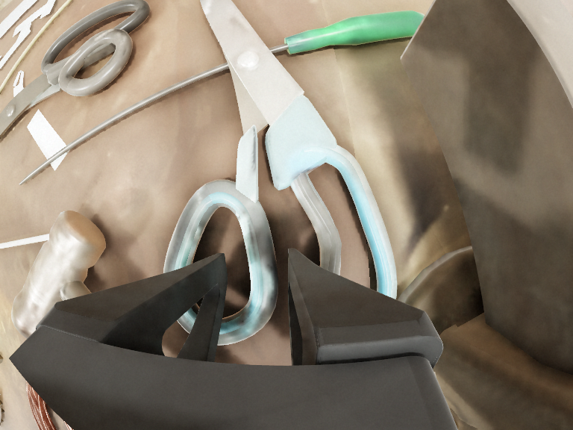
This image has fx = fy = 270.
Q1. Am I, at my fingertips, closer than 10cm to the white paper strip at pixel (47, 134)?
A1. no

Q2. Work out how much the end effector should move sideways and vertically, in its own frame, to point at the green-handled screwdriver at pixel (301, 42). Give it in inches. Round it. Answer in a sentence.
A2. In the tool frame, pointing the fingers straight at the green-handled screwdriver at pixel (301, 42) calls for a shift of 1in to the right and 4in up.

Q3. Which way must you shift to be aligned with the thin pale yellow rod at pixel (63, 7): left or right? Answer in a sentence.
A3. To line up with the thin pale yellow rod at pixel (63, 7), the gripper must shift left.

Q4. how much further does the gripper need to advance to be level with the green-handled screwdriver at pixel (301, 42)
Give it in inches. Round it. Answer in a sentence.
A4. The remaining forward travel before the fingers are even with the green-handled screwdriver at pixel (301, 42) is 2in.

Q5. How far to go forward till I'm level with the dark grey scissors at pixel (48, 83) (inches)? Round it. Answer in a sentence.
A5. For the fingertips to be even with the dark grey scissors at pixel (48, 83), the arm must advance 2in.

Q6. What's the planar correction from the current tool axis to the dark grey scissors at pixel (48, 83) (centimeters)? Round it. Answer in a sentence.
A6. In the gripper's frame, pointing the fingers straight at the dark grey scissors at pixel (48, 83) calls for a shift of 15cm to the left and 10cm up.

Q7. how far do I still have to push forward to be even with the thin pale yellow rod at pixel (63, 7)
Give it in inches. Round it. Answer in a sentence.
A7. The forward offset of the thin pale yellow rod at pixel (63, 7) from the gripper's fingertips along the gripper's pointing direction is 4in.

